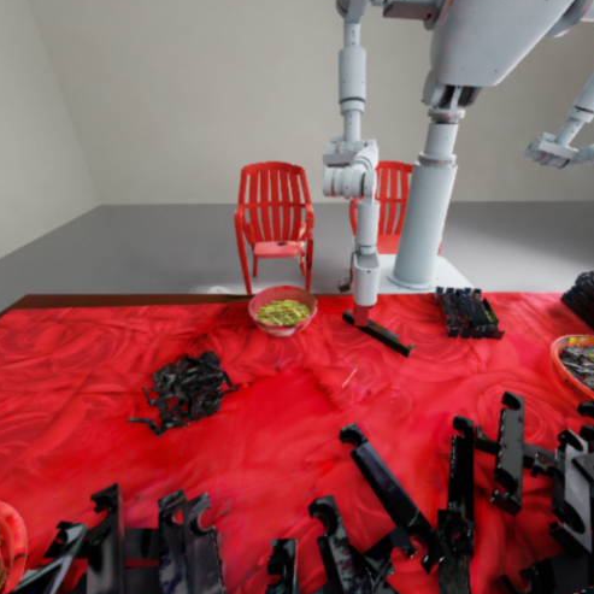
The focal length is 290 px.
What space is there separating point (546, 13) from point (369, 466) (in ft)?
3.502

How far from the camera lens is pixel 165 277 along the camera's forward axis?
6.754 feet

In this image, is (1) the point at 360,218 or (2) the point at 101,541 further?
(1) the point at 360,218

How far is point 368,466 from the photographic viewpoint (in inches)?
17.29

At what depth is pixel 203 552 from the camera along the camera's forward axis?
36.0 cm

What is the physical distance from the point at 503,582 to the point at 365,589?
0.145m

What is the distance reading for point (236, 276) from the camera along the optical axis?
205.1cm

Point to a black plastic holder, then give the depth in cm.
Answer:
(463, 499), 40.4 cm

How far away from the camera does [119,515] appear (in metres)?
0.408

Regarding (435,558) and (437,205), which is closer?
(435,558)

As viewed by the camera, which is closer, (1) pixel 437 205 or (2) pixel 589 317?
(2) pixel 589 317

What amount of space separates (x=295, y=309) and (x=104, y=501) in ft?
1.642

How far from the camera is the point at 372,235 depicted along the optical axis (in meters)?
0.533

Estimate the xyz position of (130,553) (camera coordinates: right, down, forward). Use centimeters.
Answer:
(-19.2, 29.8, 39.0)

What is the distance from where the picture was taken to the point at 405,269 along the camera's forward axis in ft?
4.033

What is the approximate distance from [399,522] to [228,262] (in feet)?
6.673

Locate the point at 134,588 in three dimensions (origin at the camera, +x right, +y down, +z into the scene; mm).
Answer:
(-174, 315, 365)

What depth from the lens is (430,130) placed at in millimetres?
959
